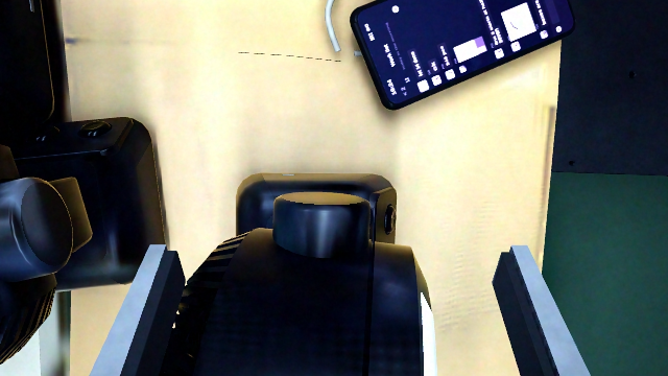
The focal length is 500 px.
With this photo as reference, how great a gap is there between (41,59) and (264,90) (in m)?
0.158

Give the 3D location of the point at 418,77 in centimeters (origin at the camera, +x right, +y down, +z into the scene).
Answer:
(6.1, -8.0, 36.2)

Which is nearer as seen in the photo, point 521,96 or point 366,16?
point 366,16

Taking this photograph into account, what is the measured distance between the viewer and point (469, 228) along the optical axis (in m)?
0.407

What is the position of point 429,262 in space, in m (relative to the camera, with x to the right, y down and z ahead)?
(0.078, 0.061, 0.409)

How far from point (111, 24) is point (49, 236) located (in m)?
0.221

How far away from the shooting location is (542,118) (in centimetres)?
39.8

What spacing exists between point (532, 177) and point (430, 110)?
0.100 metres

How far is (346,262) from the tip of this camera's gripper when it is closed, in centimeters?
6.9

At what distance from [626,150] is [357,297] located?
783mm

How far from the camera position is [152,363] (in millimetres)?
109

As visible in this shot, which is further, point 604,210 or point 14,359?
point 604,210

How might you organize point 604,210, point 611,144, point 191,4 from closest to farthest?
1. point 191,4
2. point 611,144
3. point 604,210

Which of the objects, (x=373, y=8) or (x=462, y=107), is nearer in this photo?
(x=373, y=8)

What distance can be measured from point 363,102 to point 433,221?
0.364 ft

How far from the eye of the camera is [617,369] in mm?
1256

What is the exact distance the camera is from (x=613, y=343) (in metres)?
1.246

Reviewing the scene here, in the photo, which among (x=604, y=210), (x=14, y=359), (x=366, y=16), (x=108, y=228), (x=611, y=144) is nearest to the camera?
(x=108, y=228)

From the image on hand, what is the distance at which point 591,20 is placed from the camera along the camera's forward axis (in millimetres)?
775

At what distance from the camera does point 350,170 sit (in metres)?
0.397

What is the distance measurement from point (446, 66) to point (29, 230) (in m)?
0.282

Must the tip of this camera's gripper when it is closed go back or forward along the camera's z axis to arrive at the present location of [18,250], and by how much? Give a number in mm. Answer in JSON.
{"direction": "forward", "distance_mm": 65}

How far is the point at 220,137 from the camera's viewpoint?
0.389 meters

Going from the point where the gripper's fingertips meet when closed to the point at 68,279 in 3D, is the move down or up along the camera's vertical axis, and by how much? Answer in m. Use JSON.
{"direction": "down", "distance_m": 0.041}

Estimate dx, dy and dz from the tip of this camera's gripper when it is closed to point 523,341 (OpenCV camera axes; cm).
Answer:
(4.1, 1.4, -1.9)

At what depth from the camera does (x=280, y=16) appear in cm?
37.9

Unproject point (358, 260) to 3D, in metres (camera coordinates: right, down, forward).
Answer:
(0.010, 0.029, 0.201)
